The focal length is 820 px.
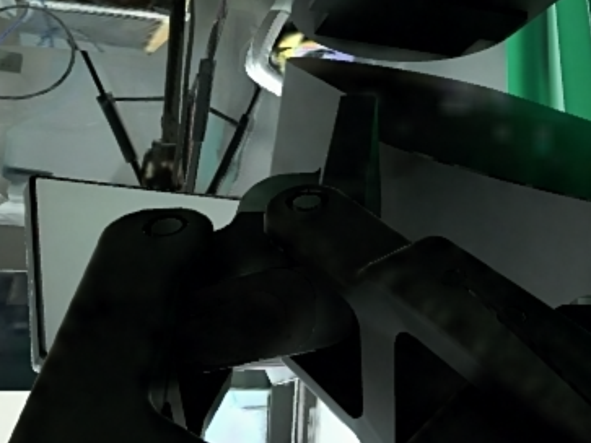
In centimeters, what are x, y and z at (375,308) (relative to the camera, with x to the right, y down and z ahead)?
(1.0, 1.0, 9.6)

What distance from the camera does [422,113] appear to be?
227 millimetres

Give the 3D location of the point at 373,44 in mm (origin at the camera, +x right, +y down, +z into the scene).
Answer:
(38, -85, 390)

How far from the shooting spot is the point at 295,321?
0.117 m

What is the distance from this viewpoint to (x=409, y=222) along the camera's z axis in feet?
0.521

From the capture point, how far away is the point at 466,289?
88 mm

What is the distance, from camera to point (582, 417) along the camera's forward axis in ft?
0.237

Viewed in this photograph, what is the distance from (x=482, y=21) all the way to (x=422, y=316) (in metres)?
0.284

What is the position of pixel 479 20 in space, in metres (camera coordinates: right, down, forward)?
(0.080, -0.088, 0.343)

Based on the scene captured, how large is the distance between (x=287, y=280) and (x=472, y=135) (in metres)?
0.096

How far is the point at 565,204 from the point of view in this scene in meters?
0.138

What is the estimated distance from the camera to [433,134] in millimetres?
186

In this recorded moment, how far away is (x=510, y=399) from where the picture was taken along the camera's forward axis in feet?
0.259

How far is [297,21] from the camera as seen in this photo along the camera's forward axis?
0.369 metres
